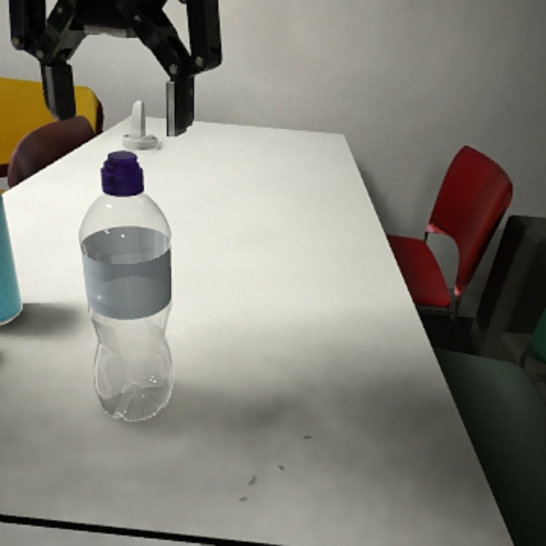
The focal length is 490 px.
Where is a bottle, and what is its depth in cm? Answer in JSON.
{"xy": [126, 244], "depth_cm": 36.5}
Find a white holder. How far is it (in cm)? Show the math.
Position in the image: (138, 126)
Edge pixels: (140, 100), (140, 150)
Size in the image = 150 - 100 = 50 px
True size ~ 12.9 cm
Distance = focal length * true size / size in the image = 490 * 12.9 / 50 = 126.4 cm
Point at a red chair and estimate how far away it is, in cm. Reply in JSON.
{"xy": [455, 210], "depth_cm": 150.3}
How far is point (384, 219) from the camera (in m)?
1.912
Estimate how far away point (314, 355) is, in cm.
56.9
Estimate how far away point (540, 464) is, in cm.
85.4
